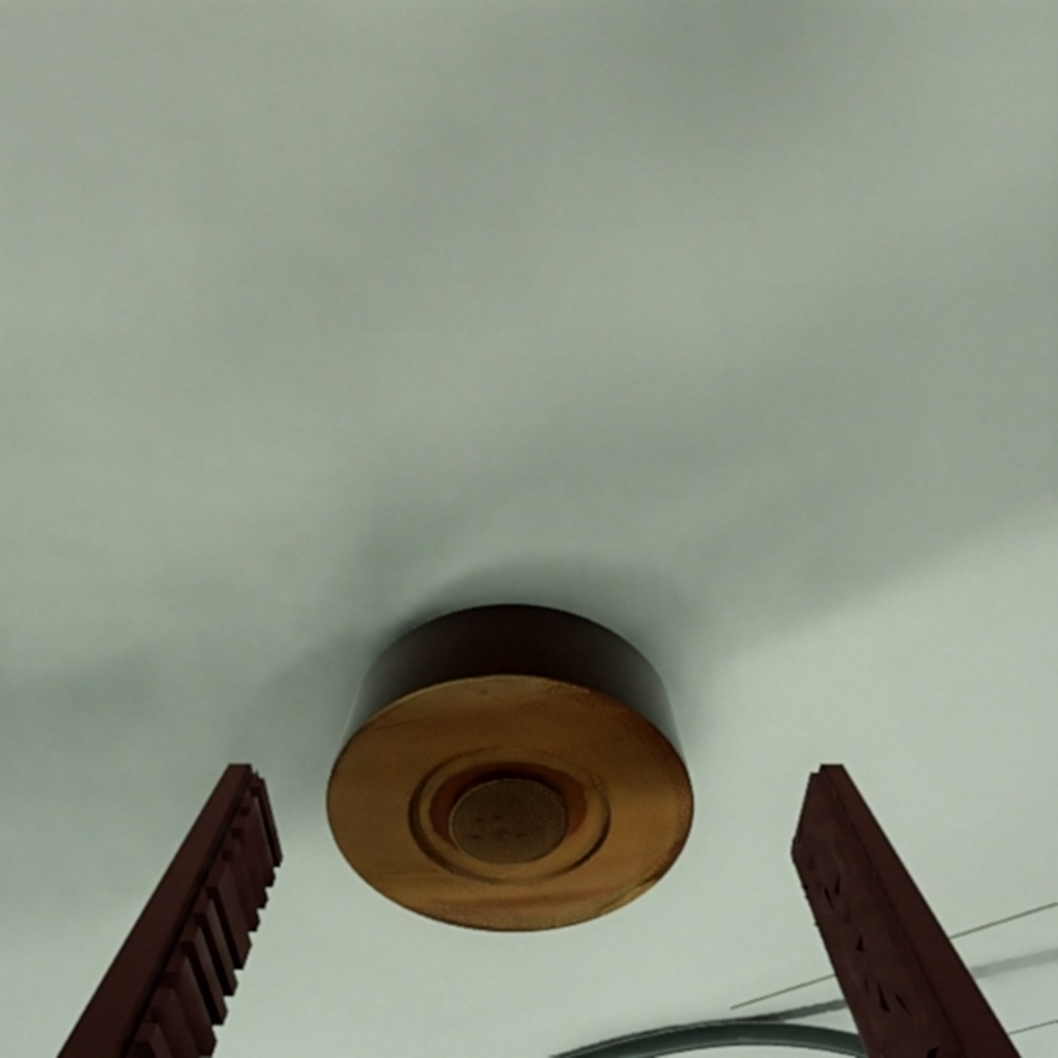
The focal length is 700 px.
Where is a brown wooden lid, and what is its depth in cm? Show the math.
Position in the image: (488, 731)
Edge pixels: (332, 767), (687, 767)
Size in the image = 687 - 332 = 355 px
Physical size: about 7.3 cm
Depth = focal length * physical size / size in the image = 700 * 7.3 / 355 = 14.4 cm
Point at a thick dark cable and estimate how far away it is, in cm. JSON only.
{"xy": [809, 1034], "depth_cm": 22.7}
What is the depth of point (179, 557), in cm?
15.3
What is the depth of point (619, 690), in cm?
14.0
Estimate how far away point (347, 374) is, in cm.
13.4
